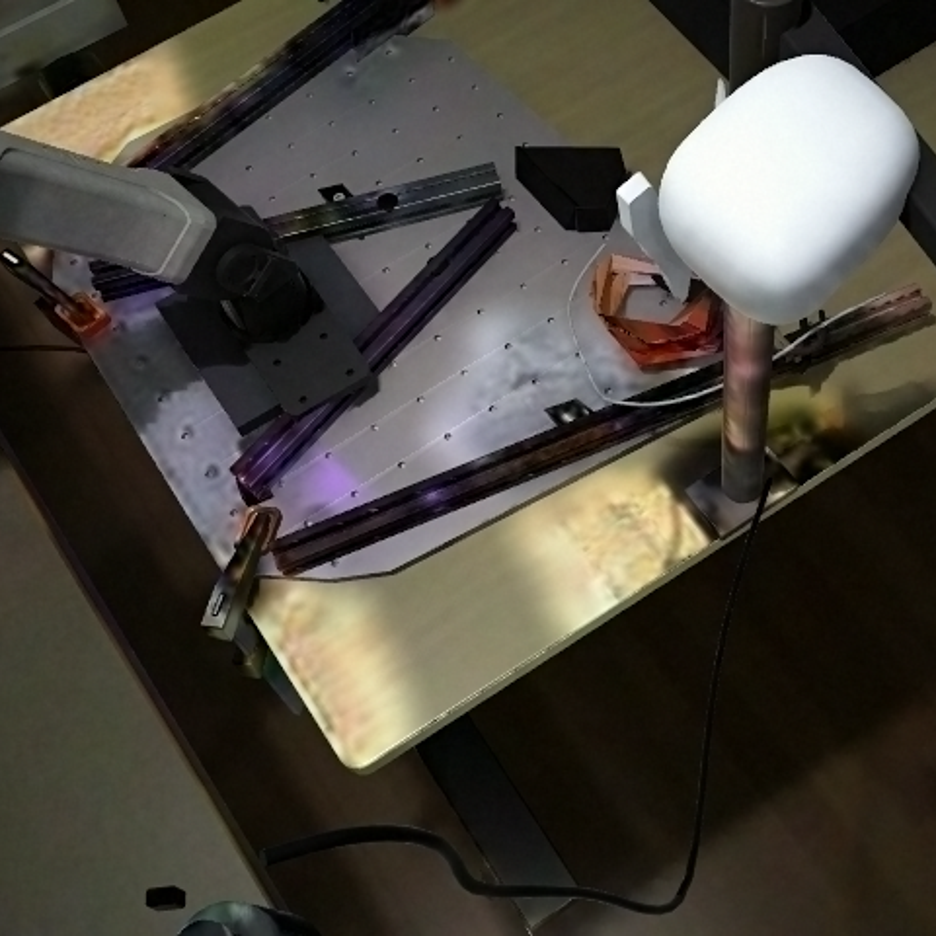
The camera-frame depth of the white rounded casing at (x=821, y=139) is 51.9cm.
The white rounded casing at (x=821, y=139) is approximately 8.3cm in width.
